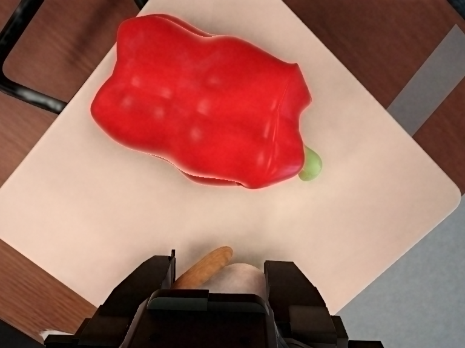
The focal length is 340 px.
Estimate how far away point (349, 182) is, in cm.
14.4
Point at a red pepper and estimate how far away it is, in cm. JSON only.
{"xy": [253, 109], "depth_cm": 9.1}
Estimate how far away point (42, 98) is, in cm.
19.1
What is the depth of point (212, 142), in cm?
9.3
